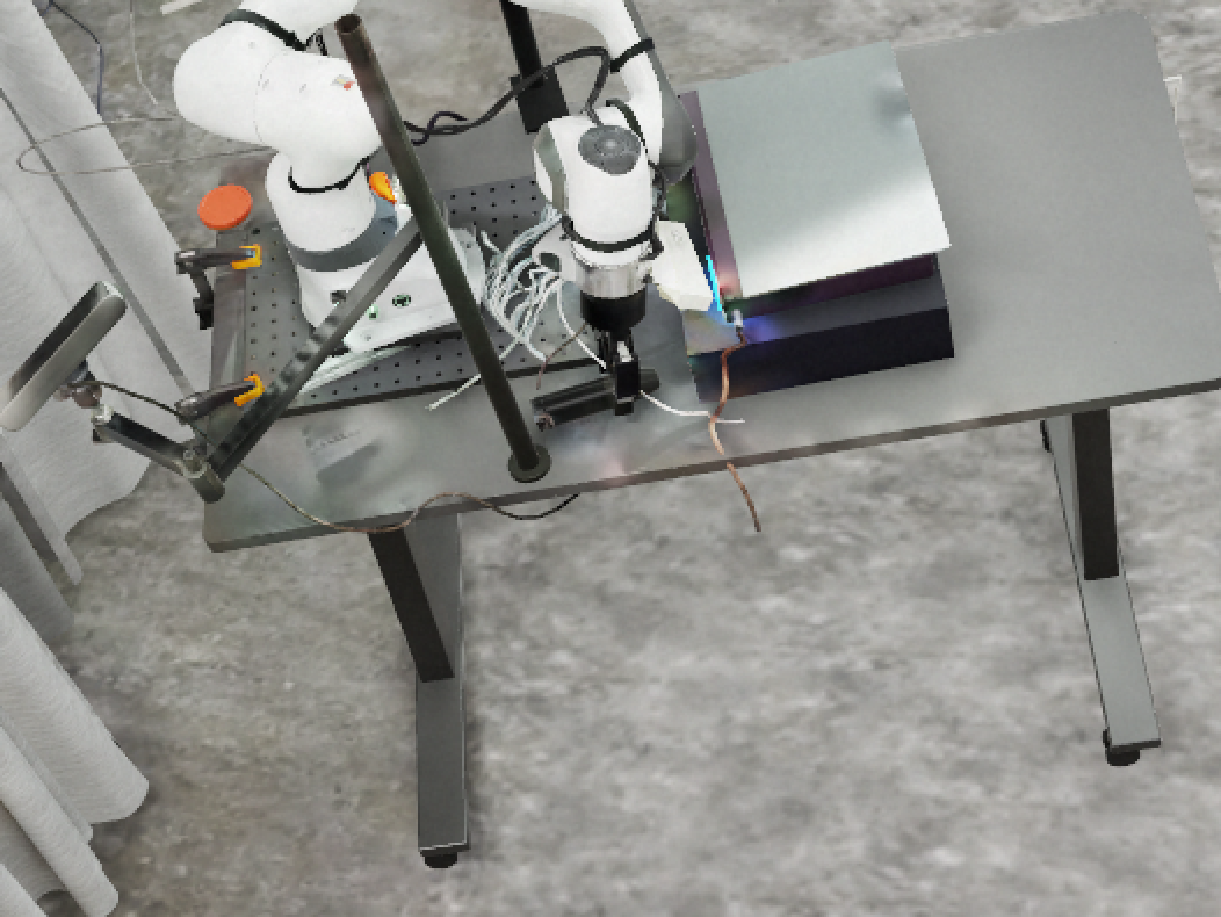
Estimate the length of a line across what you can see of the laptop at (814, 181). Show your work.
True size ≈ 26.4 cm
Edge pixels: (701, 214), (921, 151)
Apparent size = √((921 - 701)² + (214 - 151)²) = 229 px
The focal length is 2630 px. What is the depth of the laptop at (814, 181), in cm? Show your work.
Distance from the camera = focal length · true size / apparent size = 2630 · 26.4 / 229 = 303.2 cm
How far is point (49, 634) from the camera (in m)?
3.975
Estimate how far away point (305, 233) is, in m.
2.999
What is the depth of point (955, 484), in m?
3.988
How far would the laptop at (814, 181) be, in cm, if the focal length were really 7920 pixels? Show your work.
Distance from the camera = focal length · true size / apparent size = 7920 · 26.4 / 229 = 913.0 cm
